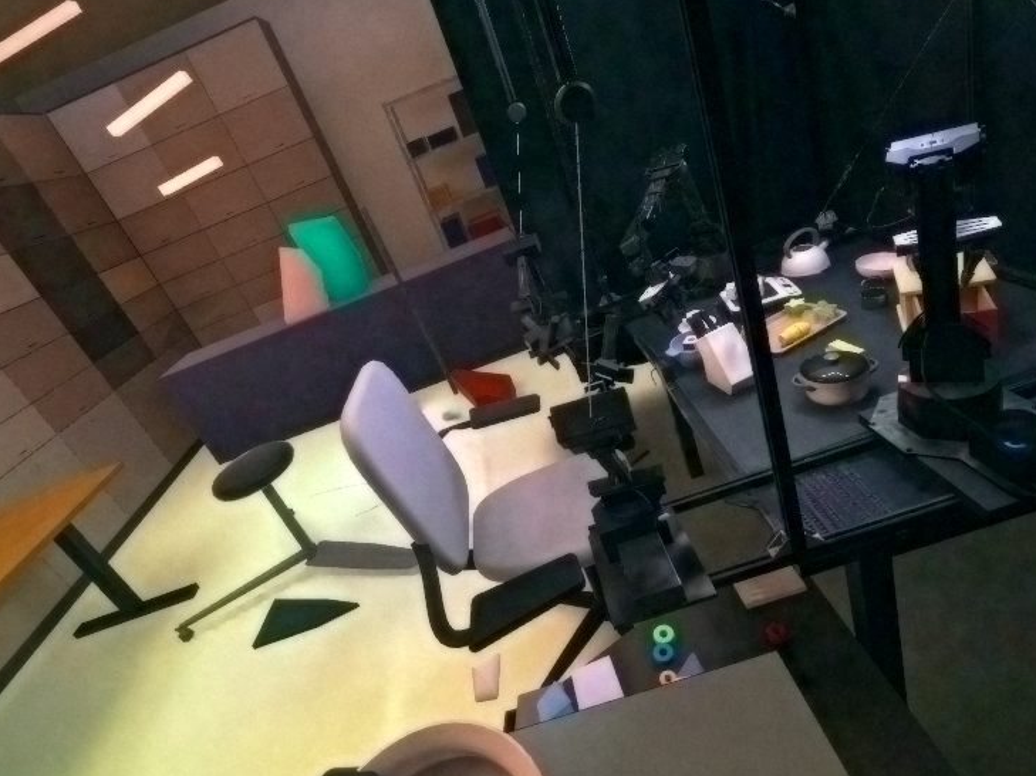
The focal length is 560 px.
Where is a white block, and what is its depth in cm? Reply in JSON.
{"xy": [728, 348], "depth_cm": 119.9}
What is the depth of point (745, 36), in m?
1.596
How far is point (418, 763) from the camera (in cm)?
48.3
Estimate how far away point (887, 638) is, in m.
0.917
